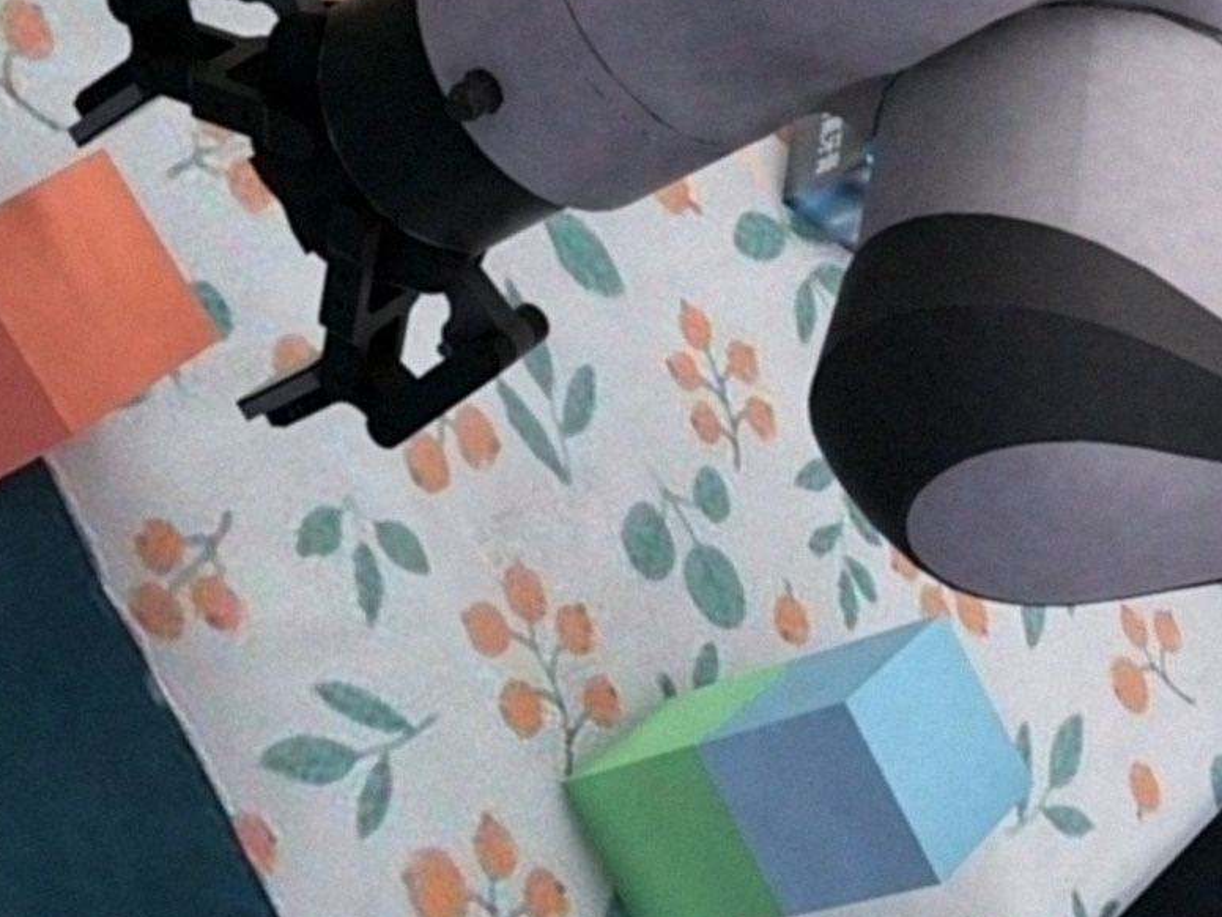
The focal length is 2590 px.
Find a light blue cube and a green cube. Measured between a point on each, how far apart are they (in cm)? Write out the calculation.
Light blue cube: pixel (917, 760), depth ≈ 86.6 cm
Green cube: pixel (684, 883), depth ≈ 92.9 cm
Gap in the image plane ≈ 9.0 cm
Depth gap = 92.9 - 86.6 = 6.3 cm
Total distance = √(gap in the image plane² + depth gap²) = √(9.0² + 6.3²) = 11.0 cm
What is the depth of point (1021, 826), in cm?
112.7
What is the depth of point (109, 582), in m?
0.840
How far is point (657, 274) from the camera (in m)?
1.073
